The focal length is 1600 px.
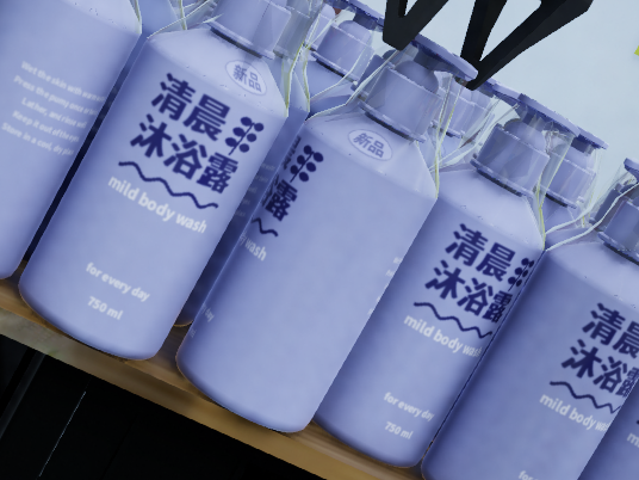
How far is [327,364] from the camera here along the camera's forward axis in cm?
83.3

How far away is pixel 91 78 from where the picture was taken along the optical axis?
79.7cm

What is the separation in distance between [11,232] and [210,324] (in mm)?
112

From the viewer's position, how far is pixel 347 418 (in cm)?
87.8

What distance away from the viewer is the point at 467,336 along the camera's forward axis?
0.875 m

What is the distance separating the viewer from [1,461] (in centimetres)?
83.0

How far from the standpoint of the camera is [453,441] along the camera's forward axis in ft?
2.907

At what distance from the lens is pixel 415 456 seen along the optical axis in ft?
2.943

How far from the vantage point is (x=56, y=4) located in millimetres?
777

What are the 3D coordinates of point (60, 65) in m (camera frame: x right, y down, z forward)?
(-0.126, -0.085, 0.785)

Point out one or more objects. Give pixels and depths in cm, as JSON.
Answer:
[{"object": "purple pump bottle", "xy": [352, 221], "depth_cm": 80.7}]

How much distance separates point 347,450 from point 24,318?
0.648ft

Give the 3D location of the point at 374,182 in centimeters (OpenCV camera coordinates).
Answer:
(2.8, -2.9, 80.4)

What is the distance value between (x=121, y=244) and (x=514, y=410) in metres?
0.236

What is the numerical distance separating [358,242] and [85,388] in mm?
161
